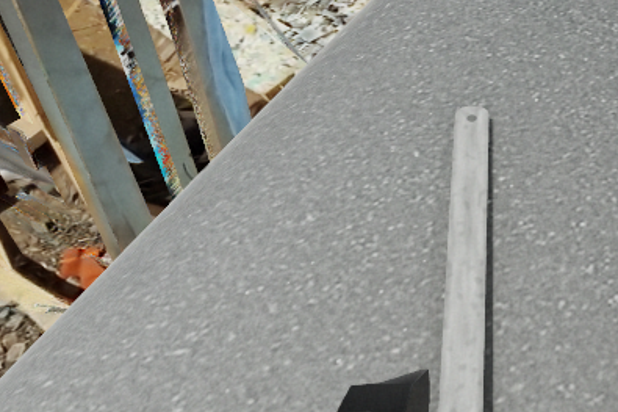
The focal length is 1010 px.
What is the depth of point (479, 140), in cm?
38.8
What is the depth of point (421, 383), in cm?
20.9
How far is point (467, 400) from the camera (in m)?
0.31
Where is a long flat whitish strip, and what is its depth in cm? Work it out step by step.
Pixel: (471, 215)
Opposite edges: (446, 278), (484, 280)
Span in pixels = √((484 − 446)² + (280 − 278)²) = 38 px
Physical span ≈ 1.3 cm
Depth = focal length × physical span ÷ span in pixels = 1010 × 1.3 ÷ 38 = 34.6 cm
